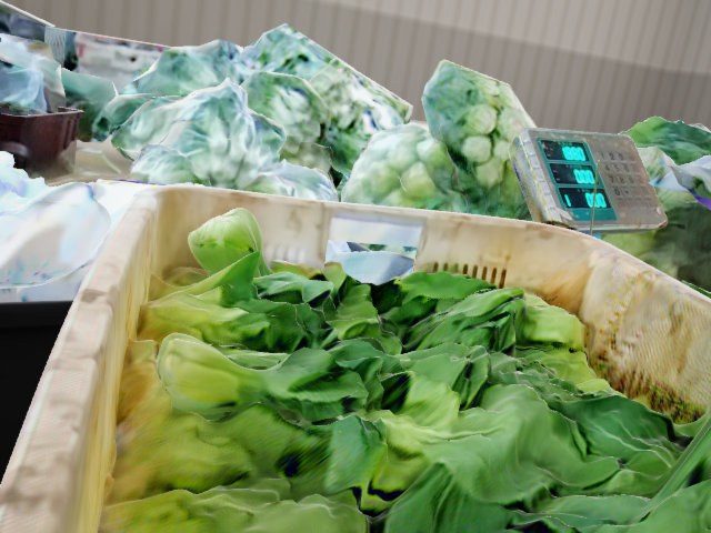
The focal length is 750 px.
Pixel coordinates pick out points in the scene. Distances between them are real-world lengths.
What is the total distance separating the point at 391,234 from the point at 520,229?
0.462 ft

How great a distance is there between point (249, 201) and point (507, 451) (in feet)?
1.20

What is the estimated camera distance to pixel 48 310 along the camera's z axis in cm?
68.8

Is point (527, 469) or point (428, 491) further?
point (527, 469)

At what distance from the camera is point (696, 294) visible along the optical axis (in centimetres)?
61.4

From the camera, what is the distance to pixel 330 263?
29.81 inches

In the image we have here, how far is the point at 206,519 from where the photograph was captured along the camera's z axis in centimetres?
39.3

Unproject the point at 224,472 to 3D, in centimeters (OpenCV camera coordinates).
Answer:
(-7.9, 12.5, 45.5)

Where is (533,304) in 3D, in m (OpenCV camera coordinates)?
(0.181, 0.039, 0.760)

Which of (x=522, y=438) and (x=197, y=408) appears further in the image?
(x=522, y=438)

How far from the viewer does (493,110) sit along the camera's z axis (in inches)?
61.16

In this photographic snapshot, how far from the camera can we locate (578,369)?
697 millimetres

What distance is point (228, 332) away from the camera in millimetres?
557

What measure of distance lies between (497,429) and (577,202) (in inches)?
23.60

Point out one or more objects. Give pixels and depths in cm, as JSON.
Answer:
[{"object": "green bok choy", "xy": [213, 394], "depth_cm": 46.9}]

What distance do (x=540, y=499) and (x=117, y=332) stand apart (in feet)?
0.93

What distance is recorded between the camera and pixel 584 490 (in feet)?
1.59

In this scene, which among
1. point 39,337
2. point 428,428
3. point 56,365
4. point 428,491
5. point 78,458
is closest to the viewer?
point 78,458
